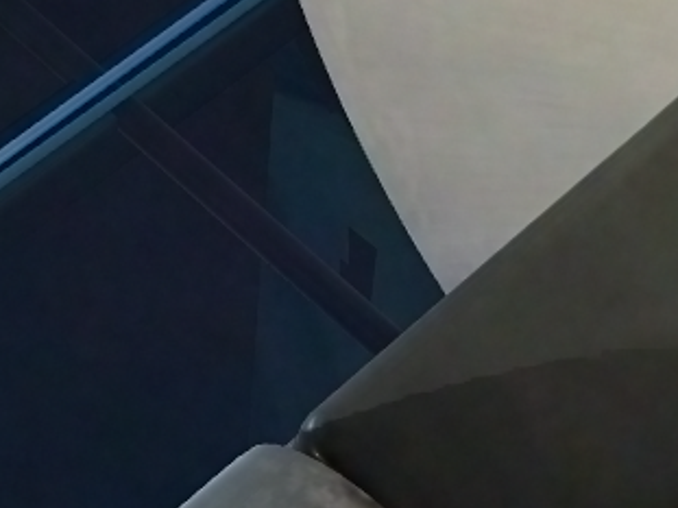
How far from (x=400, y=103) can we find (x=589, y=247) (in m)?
0.455

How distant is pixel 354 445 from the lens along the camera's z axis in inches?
10.08

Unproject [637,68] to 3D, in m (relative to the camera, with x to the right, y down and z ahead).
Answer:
(0.112, -0.069, 0.602)

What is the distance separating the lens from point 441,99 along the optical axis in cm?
70.6

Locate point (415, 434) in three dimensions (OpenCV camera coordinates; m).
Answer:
(0.013, 0.030, 0.259)

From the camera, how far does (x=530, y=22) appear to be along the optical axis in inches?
24.82

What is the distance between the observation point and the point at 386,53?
0.715 metres

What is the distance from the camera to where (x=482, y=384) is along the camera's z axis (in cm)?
26.6

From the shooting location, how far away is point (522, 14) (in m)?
0.631

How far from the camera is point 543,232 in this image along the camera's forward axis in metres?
0.283

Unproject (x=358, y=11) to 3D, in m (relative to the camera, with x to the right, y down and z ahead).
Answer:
(0.008, -0.109, 0.712)

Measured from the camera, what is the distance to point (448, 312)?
27.1cm

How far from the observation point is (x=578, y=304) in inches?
10.92
